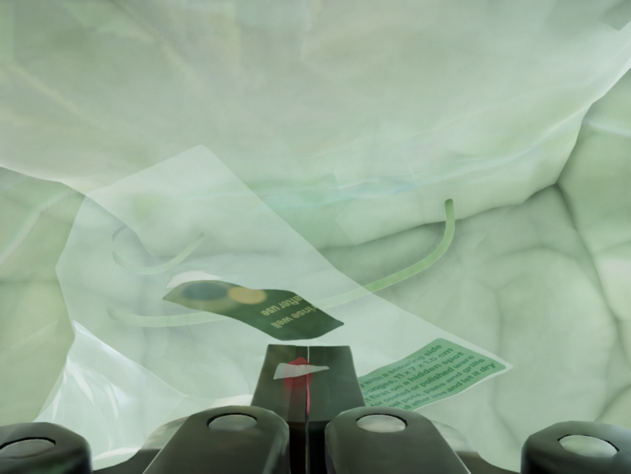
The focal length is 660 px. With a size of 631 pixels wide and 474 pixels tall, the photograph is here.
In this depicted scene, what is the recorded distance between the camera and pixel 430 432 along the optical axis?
2.57 inches

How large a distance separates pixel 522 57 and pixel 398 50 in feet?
0.087

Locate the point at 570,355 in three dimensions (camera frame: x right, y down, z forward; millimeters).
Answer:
(77, 35, 199)

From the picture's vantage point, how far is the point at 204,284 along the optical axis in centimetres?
11.0

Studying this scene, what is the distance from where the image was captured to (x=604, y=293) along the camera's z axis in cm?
20.1

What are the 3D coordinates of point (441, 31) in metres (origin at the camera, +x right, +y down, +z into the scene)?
(0.019, -0.031, 0.100)

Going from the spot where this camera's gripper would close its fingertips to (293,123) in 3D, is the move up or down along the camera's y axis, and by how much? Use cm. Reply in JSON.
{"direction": "up", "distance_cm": 4.9}

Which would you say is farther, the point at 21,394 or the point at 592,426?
the point at 21,394

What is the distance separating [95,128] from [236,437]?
69 mm

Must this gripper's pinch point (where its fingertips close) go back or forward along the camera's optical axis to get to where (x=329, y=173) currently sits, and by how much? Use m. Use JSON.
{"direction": "forward", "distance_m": 0.050}

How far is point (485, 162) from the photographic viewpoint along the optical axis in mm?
178

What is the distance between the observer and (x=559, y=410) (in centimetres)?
19.9

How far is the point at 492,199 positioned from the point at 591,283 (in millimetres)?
40

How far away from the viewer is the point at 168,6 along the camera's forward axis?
2.92 inches

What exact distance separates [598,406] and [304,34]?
0.539ft

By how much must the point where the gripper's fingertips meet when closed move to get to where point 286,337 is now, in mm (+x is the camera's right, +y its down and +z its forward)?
(-5, -10, 5)

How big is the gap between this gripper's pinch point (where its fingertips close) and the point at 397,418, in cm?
4.6

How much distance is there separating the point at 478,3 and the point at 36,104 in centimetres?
6.8

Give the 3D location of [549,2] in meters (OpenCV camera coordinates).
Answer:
(0.035, -0.035, 0.100)

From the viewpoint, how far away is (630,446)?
0.062m

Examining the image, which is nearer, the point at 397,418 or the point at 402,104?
the point at 397,418

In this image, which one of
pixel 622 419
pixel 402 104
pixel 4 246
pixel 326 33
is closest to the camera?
pixel 326 33

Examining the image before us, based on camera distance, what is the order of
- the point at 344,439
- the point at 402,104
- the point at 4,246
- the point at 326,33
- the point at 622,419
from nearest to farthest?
1. the point at 344,439
2. the point at 326,33
3. the point at 402,104
4. the point at 4,246
5. the point at 622,419

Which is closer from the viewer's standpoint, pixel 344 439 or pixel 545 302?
pixel 344 439

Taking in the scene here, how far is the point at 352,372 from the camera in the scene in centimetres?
9.5

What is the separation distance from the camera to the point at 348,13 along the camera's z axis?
0.282ft

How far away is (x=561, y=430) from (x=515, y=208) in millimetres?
145
